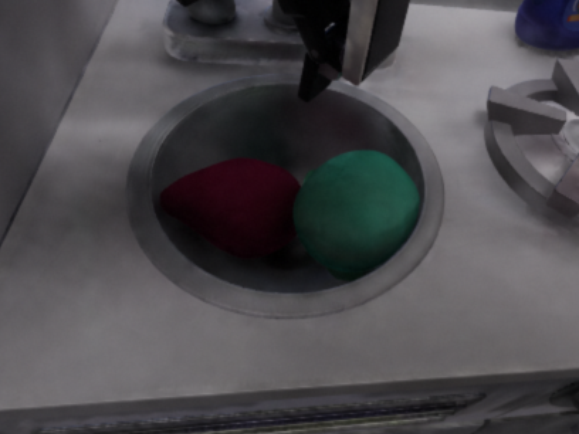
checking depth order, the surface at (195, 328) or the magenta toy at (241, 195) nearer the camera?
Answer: The surface at (195, 328)
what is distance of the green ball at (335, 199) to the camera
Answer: 22.3cm
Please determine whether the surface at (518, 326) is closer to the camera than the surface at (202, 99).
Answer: Yes
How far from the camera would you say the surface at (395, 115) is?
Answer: 28.2cm
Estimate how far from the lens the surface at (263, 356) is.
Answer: 19.8cm
